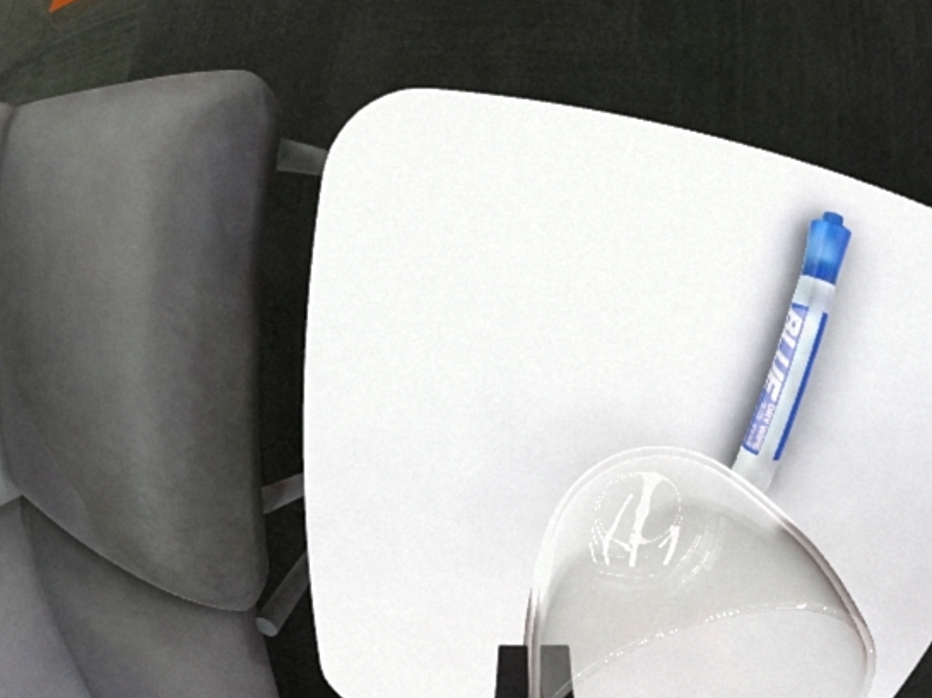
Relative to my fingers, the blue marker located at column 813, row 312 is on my right.
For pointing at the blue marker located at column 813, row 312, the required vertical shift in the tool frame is up.
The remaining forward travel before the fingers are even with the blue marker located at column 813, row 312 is 3.2 in.
